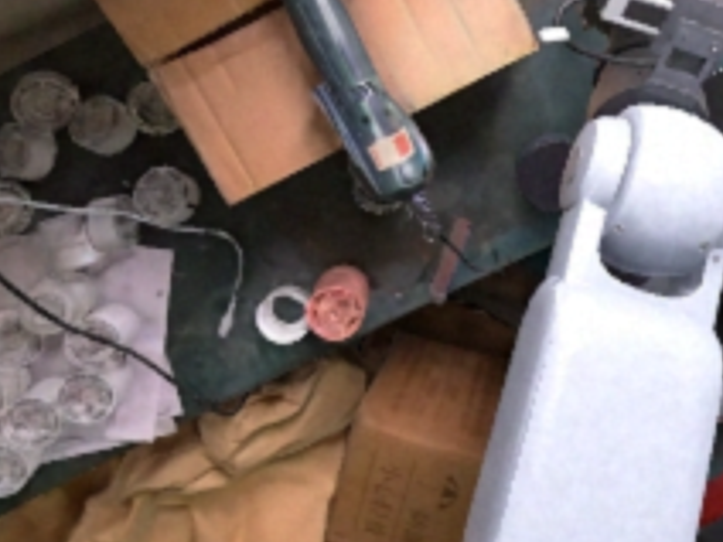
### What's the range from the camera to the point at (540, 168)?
25.0 in.

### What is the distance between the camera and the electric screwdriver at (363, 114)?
18.8 in.

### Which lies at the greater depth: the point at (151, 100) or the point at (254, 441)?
The point at (254, 441).

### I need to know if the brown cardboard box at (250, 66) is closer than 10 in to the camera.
No.

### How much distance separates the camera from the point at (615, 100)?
14.8 in.

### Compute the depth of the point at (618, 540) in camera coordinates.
12.2 in.

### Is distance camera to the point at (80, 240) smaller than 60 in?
Yes.

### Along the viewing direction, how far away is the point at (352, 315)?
27.8 in.

